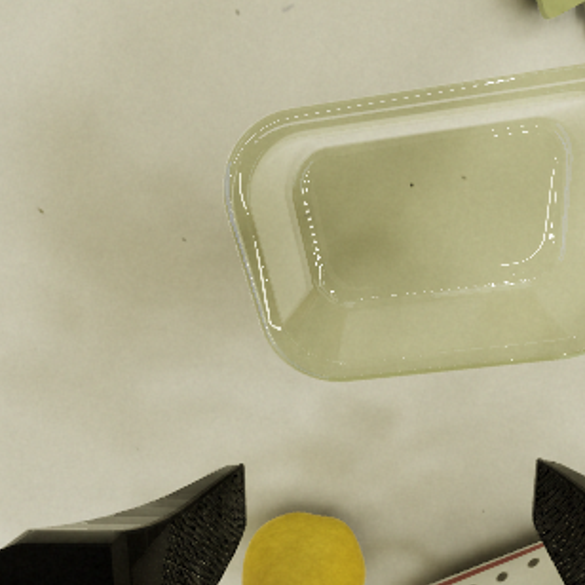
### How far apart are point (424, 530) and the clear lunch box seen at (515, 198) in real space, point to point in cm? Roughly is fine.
22

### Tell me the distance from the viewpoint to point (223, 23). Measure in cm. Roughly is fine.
18

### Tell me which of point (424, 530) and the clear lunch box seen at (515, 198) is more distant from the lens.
point (424, 530)

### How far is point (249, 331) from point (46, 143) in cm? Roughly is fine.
11

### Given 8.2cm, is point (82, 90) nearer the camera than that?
Nope.

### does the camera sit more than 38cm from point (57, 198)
Nope.

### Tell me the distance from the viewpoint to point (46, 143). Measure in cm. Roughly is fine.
22

